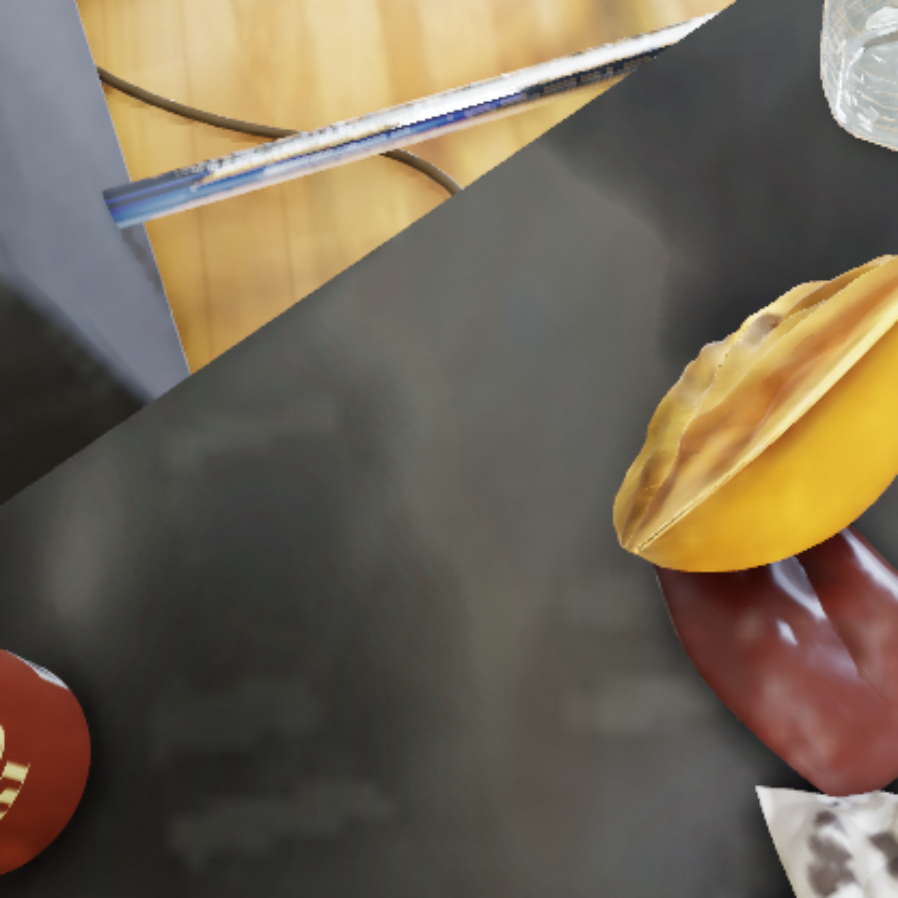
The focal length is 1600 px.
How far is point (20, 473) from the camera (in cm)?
87.6
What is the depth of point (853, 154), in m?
0.545
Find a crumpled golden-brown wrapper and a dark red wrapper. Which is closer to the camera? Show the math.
Crumpled golden-brown wrapper: pixel (838, 432), depth: about 42.5 cm
Dark red wrapper: pixel (791, 663), depth: about 46.8 cm
Compare the depths: 42.5 < 46.8
Closer: crumpled golden-brown wrapper
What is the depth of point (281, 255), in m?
1.047
